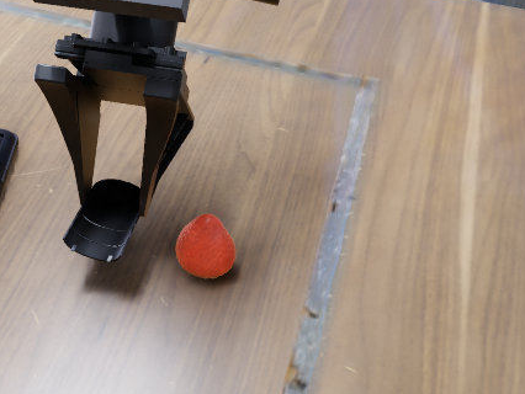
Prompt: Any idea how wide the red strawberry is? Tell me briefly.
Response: About 41 millimeters.

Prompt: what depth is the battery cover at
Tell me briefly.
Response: 545 millimeters or so.

